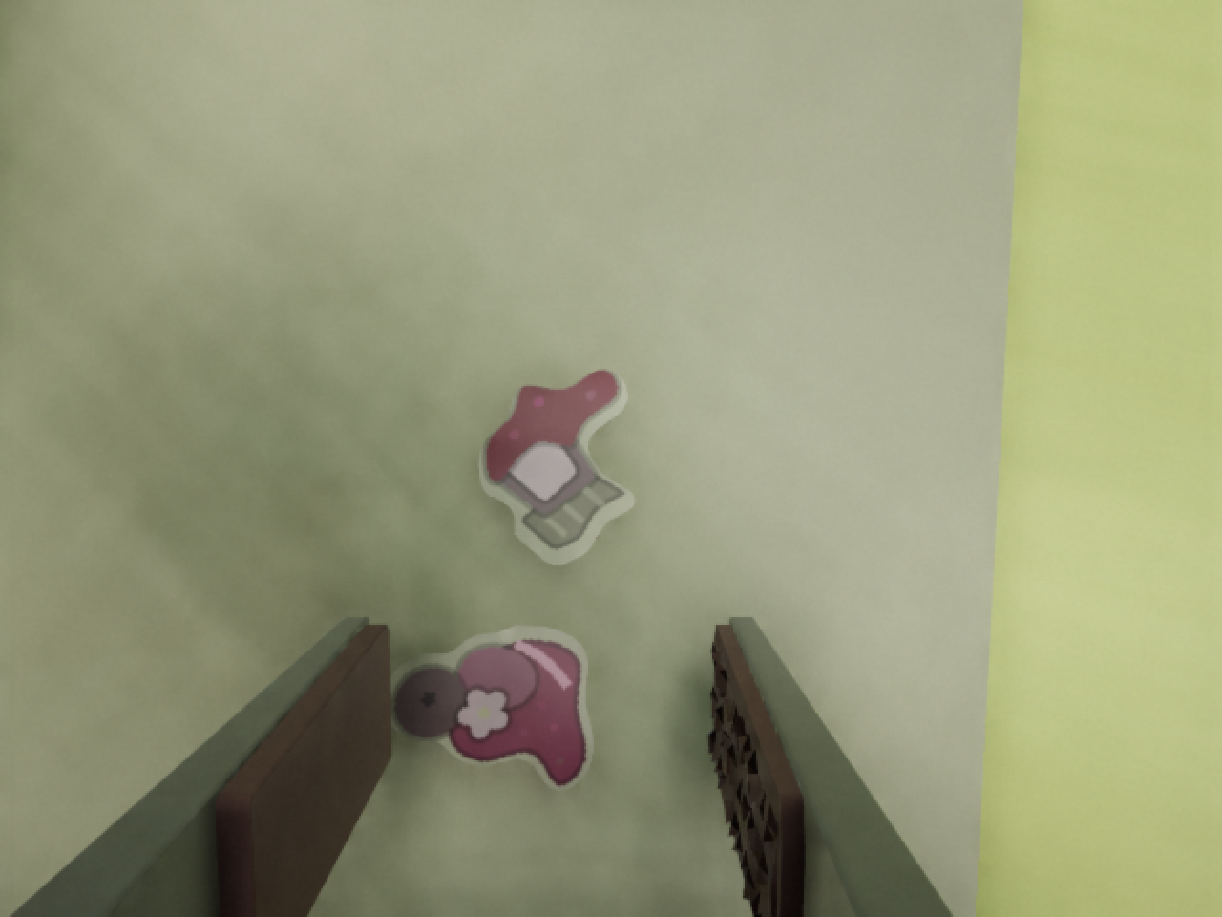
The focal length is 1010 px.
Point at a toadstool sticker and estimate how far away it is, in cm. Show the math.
Pixel: (545, 434)
Edge pixels: (551, 388), (560, 565)
Size in pixels = sqrt((560 - 551)**2 + (565 - 388)**2) = 177 px
Actual size ~ 3.1 cm
Depth = focal length * actual size / size in pixels = 1010 * 3.1 / 177 = 17.7 cm
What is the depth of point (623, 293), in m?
0.181
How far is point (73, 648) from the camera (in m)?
0.166
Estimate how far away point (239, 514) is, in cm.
17.1
